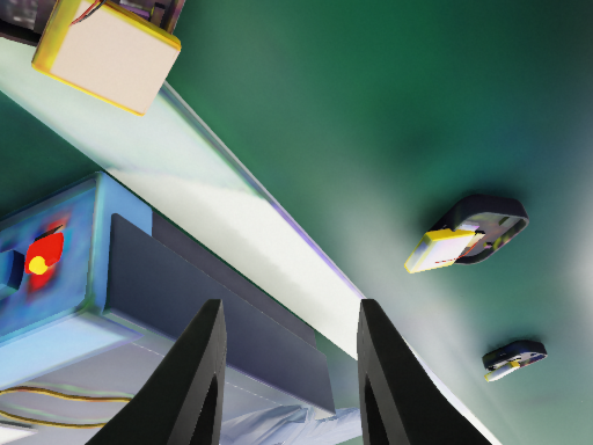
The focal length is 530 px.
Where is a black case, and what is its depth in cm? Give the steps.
Location: (473, 216)
Opposite edges: (421, 271), (512, 198)
Span in pixels = sqrt((512 - 421)**2 + (271 - 198)**2) = 117 px
Physical span ~ 6.0 cm
Depth = focal length * physical span / span in pixels = 530 * 6.0 / 117 = 27.2 cm
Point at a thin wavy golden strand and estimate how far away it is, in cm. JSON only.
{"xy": [41, 391], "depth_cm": 23.5}
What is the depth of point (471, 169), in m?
0.255
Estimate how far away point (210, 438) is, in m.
0.101
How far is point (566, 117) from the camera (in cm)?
23.3
